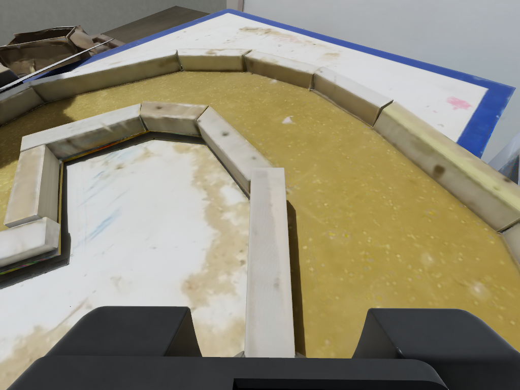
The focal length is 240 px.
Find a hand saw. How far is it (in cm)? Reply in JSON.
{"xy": [57, 63], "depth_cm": 41.4}
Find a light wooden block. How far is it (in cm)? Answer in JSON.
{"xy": [270, 338], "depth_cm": 12.7}
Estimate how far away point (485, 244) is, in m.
0.20
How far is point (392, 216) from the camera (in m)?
0.21
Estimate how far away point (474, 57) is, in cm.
70.5
